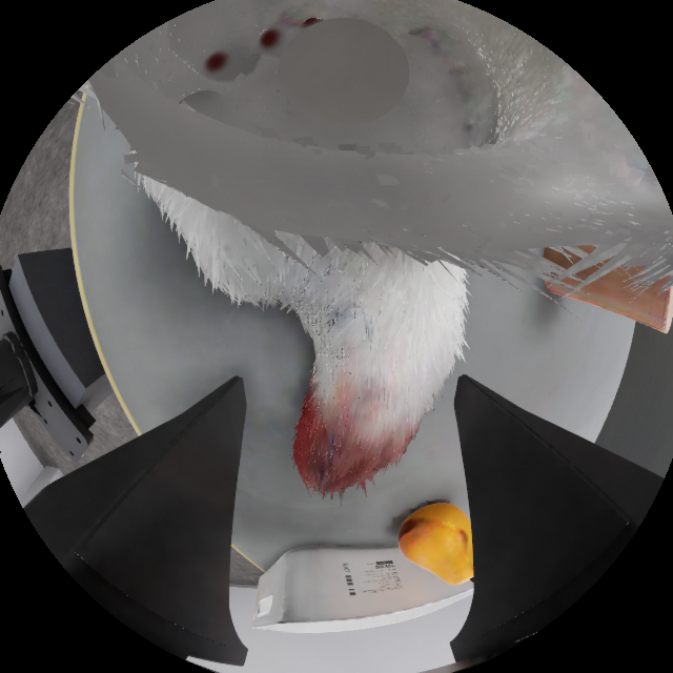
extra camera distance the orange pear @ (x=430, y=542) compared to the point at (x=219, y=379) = 21 millimetres
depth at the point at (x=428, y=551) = 138 millimetres
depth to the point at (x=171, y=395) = 120 millimetres
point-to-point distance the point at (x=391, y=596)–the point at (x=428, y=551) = 74 millimetres
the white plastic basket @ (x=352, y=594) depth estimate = 134 millimetres
